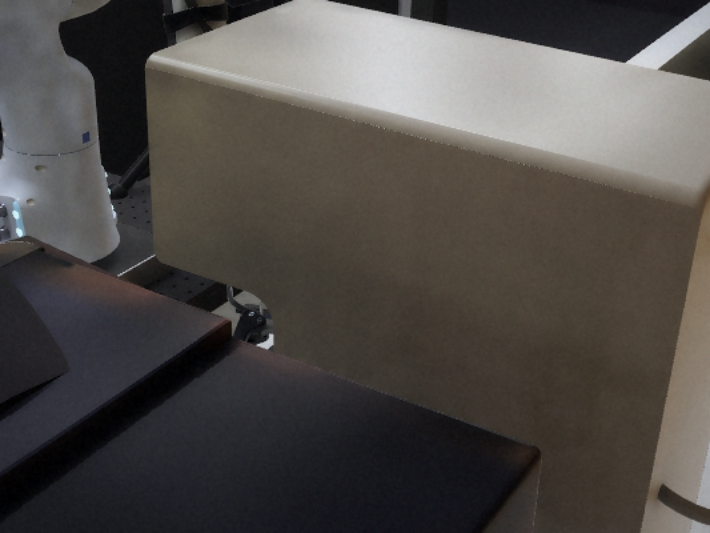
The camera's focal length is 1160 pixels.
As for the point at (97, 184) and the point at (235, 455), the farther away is the point at (97, 184).
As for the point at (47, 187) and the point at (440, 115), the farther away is the point at (47, 187).
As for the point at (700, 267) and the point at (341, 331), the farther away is the point at (341, 331).
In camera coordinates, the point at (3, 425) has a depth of 0.456 m.
